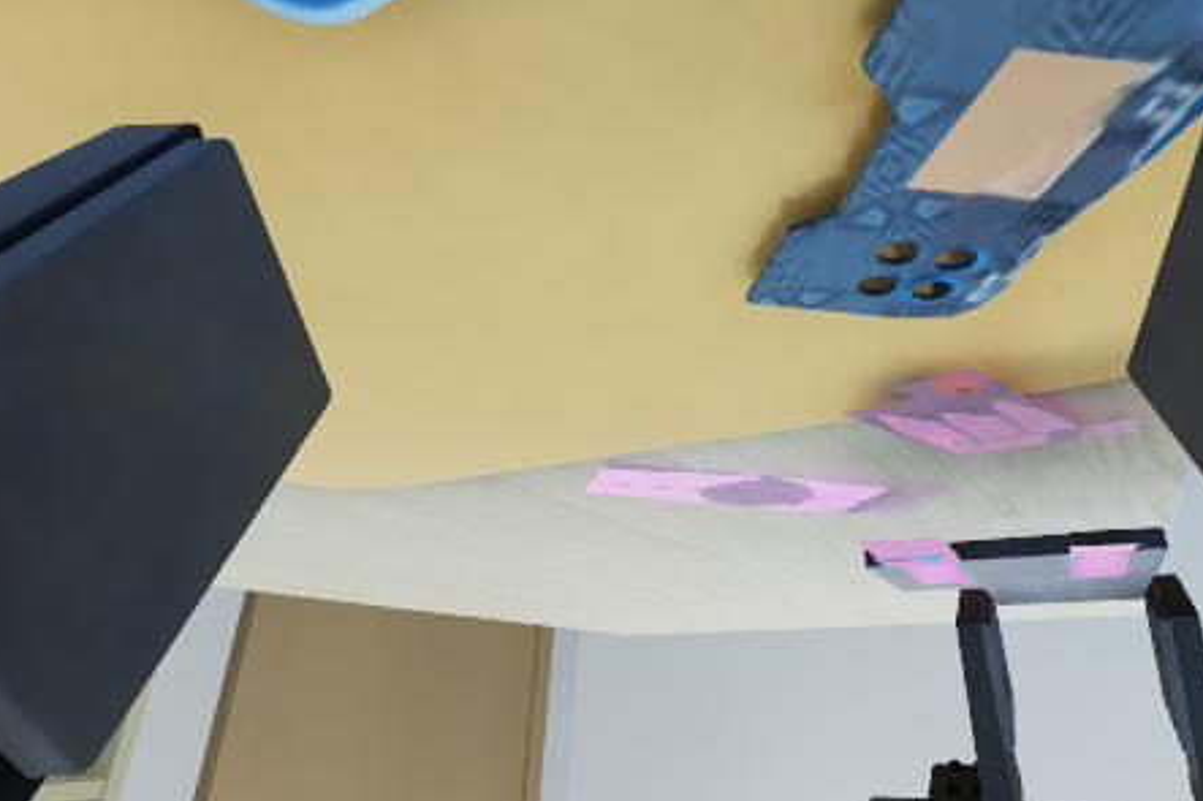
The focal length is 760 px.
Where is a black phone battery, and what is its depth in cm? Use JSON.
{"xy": [1125, 555], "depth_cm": 16.7}
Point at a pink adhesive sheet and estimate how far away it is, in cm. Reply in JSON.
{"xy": [685, 479], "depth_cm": 27.1}
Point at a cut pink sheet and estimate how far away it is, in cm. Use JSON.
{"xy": [997, 427], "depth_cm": 21.6}
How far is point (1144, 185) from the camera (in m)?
0.117
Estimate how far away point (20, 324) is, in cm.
4.2
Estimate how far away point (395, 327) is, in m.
0.160
